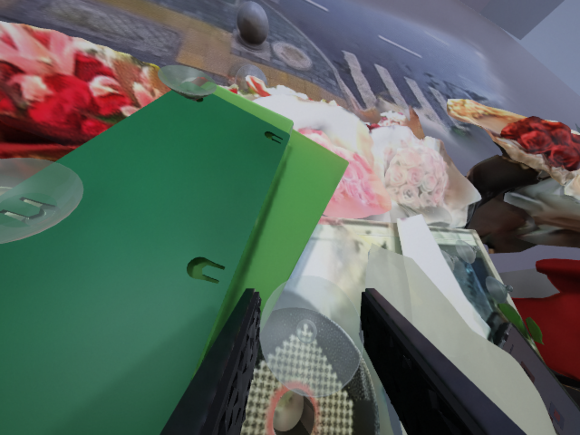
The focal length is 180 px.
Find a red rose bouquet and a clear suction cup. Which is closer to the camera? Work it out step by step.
Red rose bouquet: pixel (522, 155), depth ~ 52.2 cm
Clear suction cup: pixel (316, 342), depth ~ 8.0 cm
Compare the depths: 8.0 < 52.2
Closer to the camera: clear suction cup
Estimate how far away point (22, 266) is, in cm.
7.3
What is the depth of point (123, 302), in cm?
7.9
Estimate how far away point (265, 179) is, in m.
0.15
